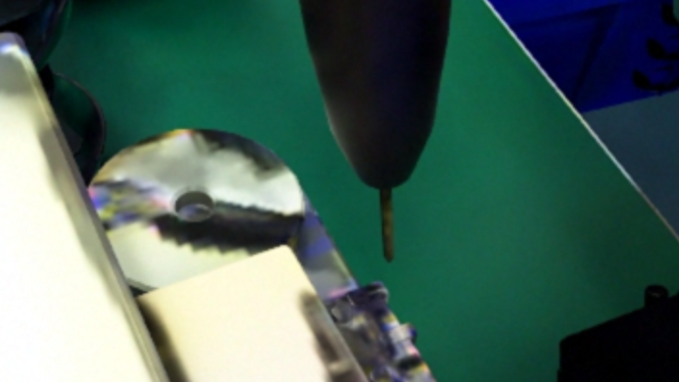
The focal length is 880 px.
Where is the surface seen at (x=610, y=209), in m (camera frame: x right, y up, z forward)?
(0.106, -0.007, 0.350)

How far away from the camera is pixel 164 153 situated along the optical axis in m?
0.229

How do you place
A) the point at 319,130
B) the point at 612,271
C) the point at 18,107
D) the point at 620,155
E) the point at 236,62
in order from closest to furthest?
the point at 18,107
the point at 612,271
the point at 319,130
the point at 236,62
the point at 620,155

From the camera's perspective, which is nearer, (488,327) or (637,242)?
(488,327)

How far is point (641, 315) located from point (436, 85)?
0.220 feet

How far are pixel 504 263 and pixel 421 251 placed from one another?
0.101 ft

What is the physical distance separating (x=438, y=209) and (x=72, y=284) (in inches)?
8.93

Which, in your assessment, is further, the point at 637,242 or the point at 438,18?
the point at 637,242

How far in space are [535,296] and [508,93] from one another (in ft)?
0.354

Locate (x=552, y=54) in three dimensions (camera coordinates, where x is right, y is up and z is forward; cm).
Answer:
(17.2, 11.0, 71.6)

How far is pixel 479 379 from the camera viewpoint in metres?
0.295

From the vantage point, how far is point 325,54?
0.166 m

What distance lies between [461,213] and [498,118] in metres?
0.058

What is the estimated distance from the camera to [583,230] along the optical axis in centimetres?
34.1

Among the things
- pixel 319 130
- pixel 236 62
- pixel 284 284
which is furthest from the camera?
pixel 236 62

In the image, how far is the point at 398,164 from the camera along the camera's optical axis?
19.4 centimetres

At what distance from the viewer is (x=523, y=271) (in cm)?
32.6

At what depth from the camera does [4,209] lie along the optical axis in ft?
0.456

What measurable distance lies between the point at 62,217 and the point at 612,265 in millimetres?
242

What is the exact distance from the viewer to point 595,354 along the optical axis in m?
0.181

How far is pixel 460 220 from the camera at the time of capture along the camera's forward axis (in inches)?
13.39

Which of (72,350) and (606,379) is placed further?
(606,379)

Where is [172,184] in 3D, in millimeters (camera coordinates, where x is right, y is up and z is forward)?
(-42, 2, 222)
